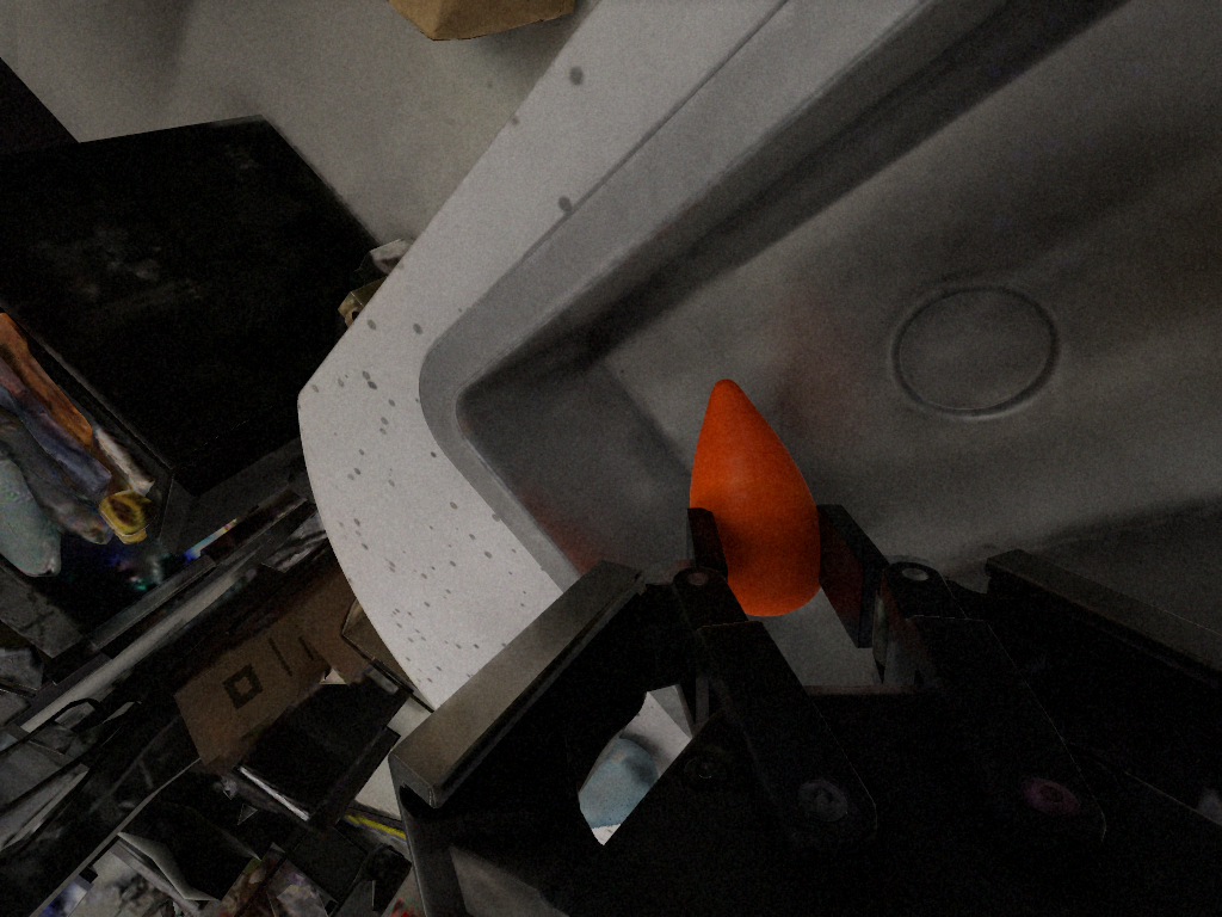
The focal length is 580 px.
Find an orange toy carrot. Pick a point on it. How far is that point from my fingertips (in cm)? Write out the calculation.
Where the fingertips would meet: pixel (761, 532), depth ≈ 16.7 cm
Orange toy carrot: pixel (761, 551), depth ≈ 15.4 cm
Forward = object depth - fingertip depth = 15.4 - 16.7 = -1.3 cm
Right of the fingertips ≈ -0.3 cm
Down from the fingertips ≈ 0.3 cm
Straight-line distance = √(forward² + right² + down²) = √((-1.3)² + (-0.3)² + 0.3²) = 1.4 cm
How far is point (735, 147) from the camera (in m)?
0.099
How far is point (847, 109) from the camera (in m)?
0.120
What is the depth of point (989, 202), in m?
0.143
